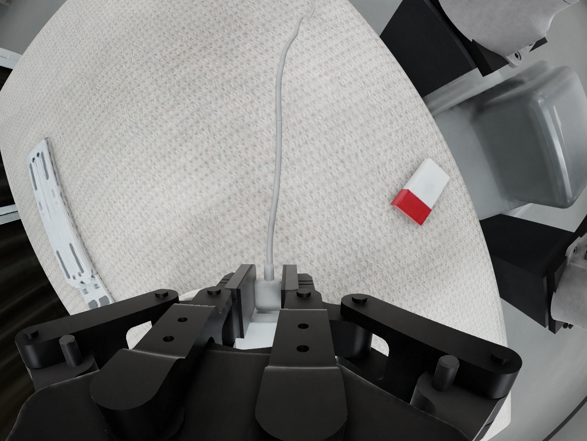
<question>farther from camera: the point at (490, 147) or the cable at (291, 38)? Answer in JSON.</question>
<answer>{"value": "point at (490, 147)"}</answer>
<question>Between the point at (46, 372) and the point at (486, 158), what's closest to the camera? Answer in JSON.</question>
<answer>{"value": "point at (46, 372)"}</answer>
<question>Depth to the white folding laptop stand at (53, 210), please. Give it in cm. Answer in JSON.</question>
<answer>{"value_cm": 25.6}</answer>
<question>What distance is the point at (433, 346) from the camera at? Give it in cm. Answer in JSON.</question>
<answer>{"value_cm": 4.9}</answer>
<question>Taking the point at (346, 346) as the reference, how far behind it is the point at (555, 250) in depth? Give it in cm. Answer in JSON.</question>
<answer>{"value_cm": 23.0}</answer>
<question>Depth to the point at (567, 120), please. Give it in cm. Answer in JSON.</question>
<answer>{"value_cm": 21.3}</answer>
